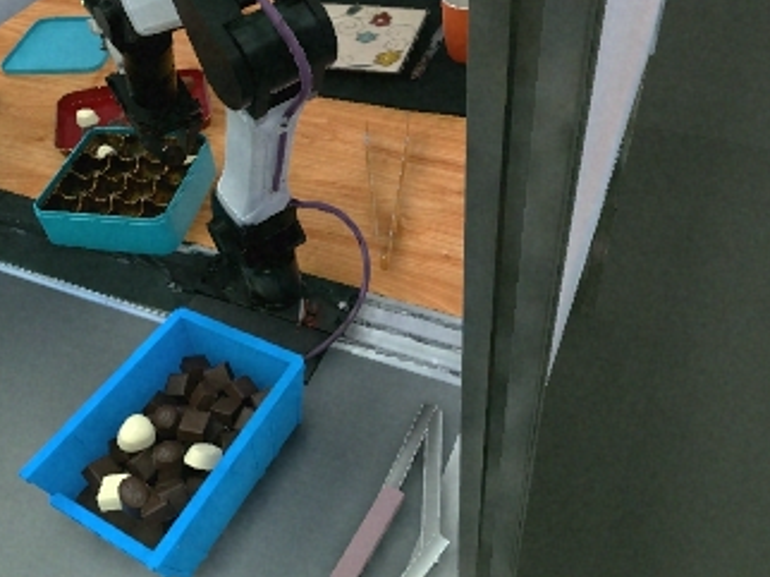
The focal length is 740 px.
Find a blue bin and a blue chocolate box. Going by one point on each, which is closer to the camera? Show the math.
Blue bin: at (173, 561), depth: about 58.5 cm
Blue chocolate box: at (187, 195), depth: about 96.3 cm
Comparison: 58.5 < 96.3
Answer: blue bin
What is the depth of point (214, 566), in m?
0.652
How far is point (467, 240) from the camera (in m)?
0.240
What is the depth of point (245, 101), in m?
0.554
